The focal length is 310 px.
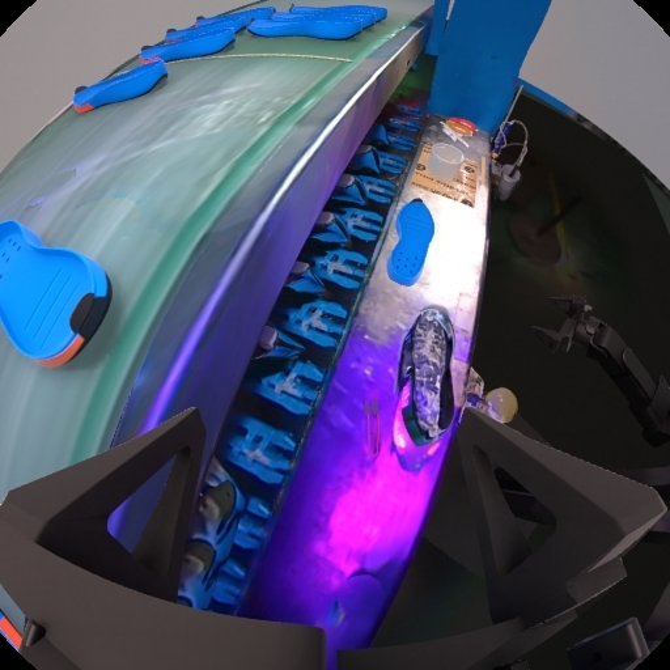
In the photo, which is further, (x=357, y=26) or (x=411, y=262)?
(x=411, y=262)

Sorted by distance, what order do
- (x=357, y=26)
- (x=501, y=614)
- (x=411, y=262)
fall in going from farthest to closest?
(x=411, y=262) → (x=357, y=26) → (x=501, y=614)

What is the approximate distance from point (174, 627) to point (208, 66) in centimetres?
59.0

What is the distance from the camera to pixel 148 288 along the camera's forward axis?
0.18 metres

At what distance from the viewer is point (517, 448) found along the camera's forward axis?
0.07 meters

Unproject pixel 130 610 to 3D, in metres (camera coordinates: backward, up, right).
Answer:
(-0.024, -0.039, -0.029)

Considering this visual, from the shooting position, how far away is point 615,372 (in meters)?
0.49

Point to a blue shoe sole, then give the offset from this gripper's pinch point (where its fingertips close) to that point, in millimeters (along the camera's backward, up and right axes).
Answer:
(60,292), offset (-59, 65, -205)

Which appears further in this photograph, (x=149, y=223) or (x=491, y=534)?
(x=149, y=223)

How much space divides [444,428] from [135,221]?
0.51 metres

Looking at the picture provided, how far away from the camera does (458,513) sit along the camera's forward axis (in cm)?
93.7

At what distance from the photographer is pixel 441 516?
93.6cm

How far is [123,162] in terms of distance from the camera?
23.8 cm

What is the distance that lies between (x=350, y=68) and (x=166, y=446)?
0.47 metres

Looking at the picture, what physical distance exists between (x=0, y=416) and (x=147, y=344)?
176 mm

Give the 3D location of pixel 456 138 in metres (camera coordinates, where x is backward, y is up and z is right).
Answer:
(-0.812, 0.642, 0.394)

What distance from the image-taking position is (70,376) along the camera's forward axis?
159 mm

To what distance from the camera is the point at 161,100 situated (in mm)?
291
